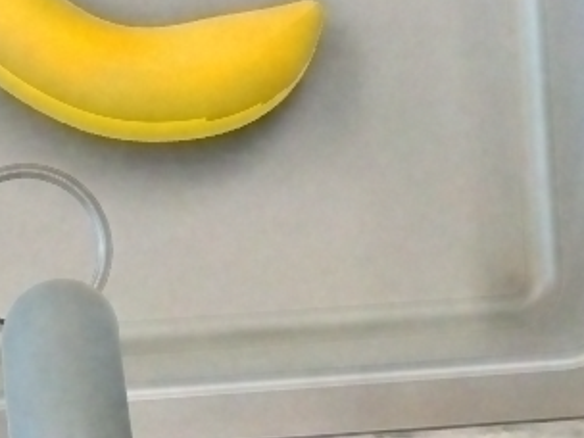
The range from the camera to the yellow toy banana seen at (87, 60) is 779 millimetres.
Of the tap spout seen at (58, 319) and the spot at pixel (367, 175), the more distant from the viewpoint is the spot at pixel (367, 175).
The estimated depth of the spot at pixel (283, 116) from the camera is 807 millimetres.
The camera sees the spot at pixel (18, 127) at a depth of 804 millimetres.
